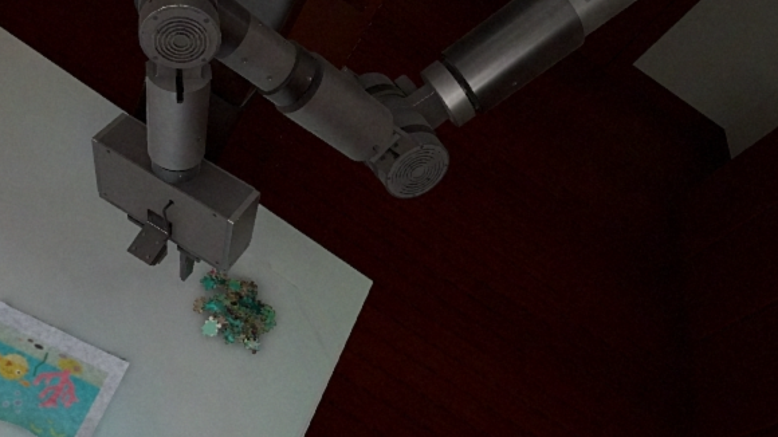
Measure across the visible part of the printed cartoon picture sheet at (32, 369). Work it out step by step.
Actual span: about 10.2 cm
Endpoints: (8, 421), (53, 327)
Apparent span = sqrt((53 - 8)^2 + (421 - 327)^2) = 104 px
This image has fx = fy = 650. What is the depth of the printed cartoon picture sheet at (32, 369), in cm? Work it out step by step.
Distance from the camera = focal length * actual span / apparent span = 650 * 10.2 / 104 = 63.7 cm
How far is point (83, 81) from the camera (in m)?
1.90
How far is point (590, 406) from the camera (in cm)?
205.6
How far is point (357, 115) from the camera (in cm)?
57.6
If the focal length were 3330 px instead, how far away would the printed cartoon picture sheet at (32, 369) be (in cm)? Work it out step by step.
Distance from the camera = focal length * actual span / apparent span = 3330 * 10.2 / 104 = 326.6 cm
